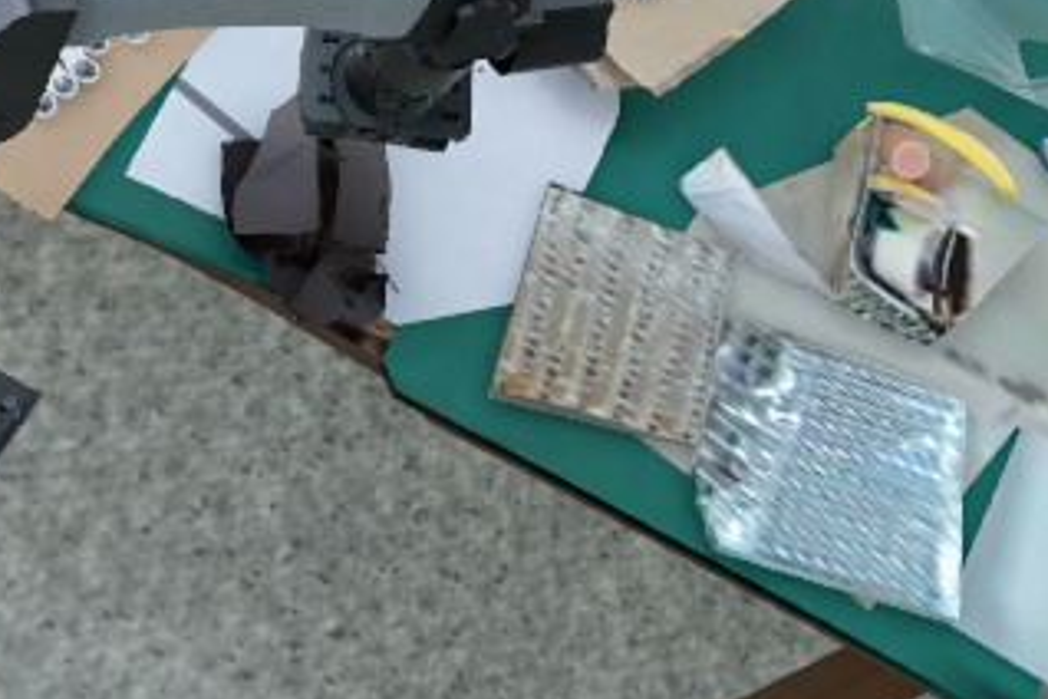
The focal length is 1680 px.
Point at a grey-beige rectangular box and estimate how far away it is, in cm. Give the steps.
Position in the image: (950, 222)
Edges: (834, 148), (982, 296)
Apparent span = sqrt((982 - 834)^2 + (296 - 148)^2) = 209 px
Physical span: about 19.3 cm
Depth = focal length * physical span / apparent span = 1680 * 19.3 / 209 = 155.1 cm
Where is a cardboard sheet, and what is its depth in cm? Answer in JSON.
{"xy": [687, 24], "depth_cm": 141.0}
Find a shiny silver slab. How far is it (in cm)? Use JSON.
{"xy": [809, 436], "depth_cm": 138.1}
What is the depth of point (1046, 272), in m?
1.639
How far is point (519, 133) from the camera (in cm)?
139.5
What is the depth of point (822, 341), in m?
1.456
